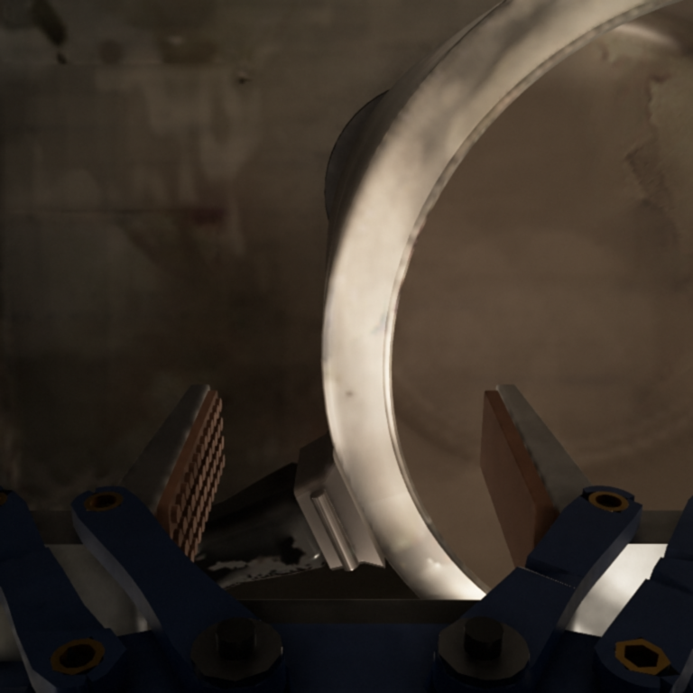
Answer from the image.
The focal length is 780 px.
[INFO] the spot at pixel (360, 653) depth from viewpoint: 0.10 metres
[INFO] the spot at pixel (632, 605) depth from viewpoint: 0.10 metres
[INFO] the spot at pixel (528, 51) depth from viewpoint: 0.20 metres
